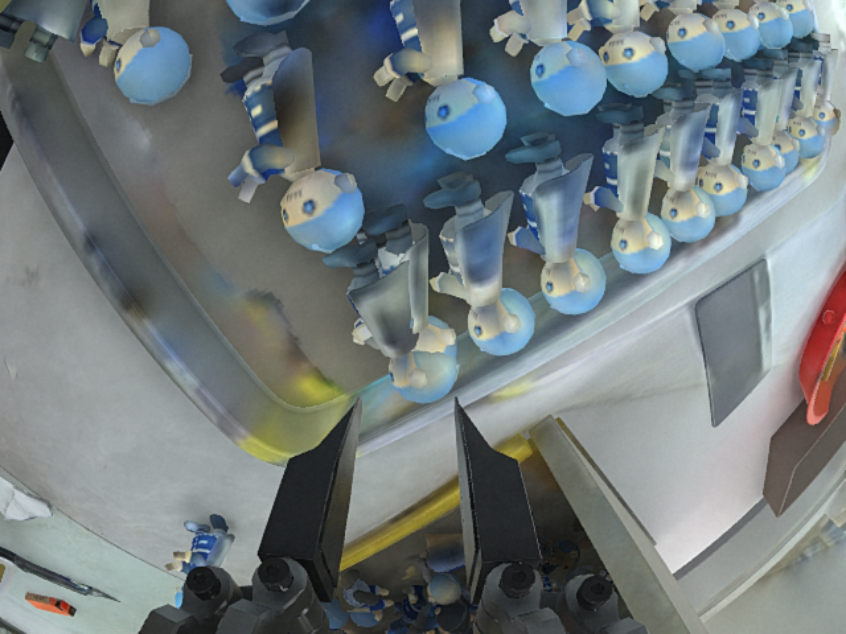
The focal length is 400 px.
What's the left-right separation from the fingertips to the spot at (176, 141), in cm? No need to be exact.
About 8 cm to the left, I think.

Is the grey rectangular slab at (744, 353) on the left or right of the gripper as seen in the photo?
Right, that's it.

Lateral shift needed to align the end effector with the spot at (537, 159), in cm? No need to be exact.
Should be 4 cm to the right.

Need the left-right offset of the spot at (333, 383) wrt the fingertips. [cm] No need to be exact.
That's 3 cm to the left.

If I'm looking through this camera, how far away is the grey rectangular slab, in cm? No need to be exact.
22 cm from the camera.

How far is the spot at (537, 159) in front of your fingers, counting only the gripper's forward direction, in cm? No need to be exact.
Estimated 2 cm.

Does the hand's line of travel pass the figurine located at (430, 329) at a distance of 2.7 cm or less?
yes

